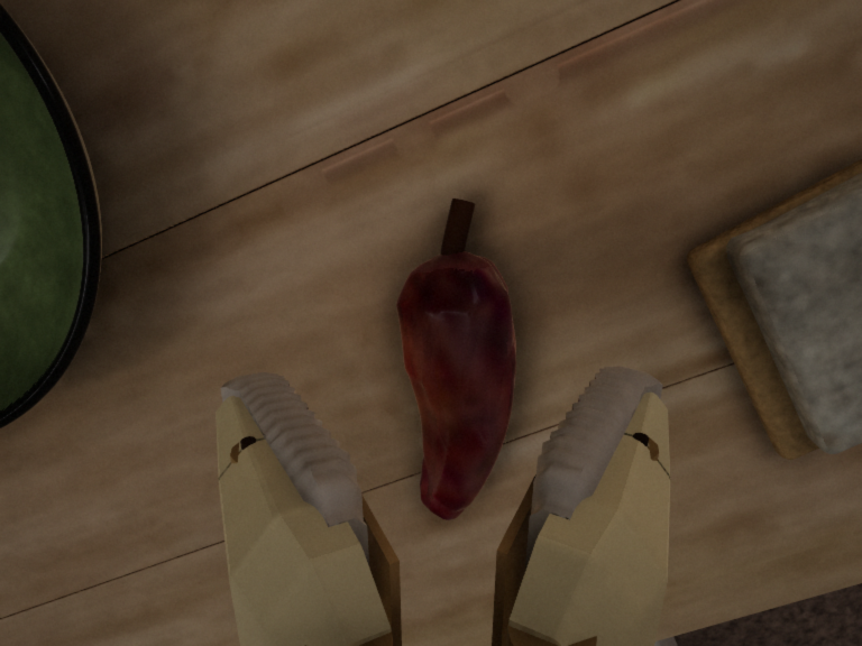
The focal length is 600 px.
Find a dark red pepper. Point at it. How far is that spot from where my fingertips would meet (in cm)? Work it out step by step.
Where the fingertips would meet: at (440, 406), depth: about 17.9 cm
Dark red pepper: at (456, 411), depth: about 24.9 cm
Ahead = object depth - fingertip depth = 24.9 - 17.9 = 7.0 cm
Right of the fingertips: about 0.8 cm
Down from the fingertips: about 1.2 cm
Total distance = sqrt(ahead^2 + right^2 + down^2) = sqrt(7.0^2 + 0.8^2 + 1.2^2) = 7.1 cm
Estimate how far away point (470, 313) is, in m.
0.23
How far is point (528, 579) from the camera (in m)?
0.09
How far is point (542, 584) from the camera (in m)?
0.09
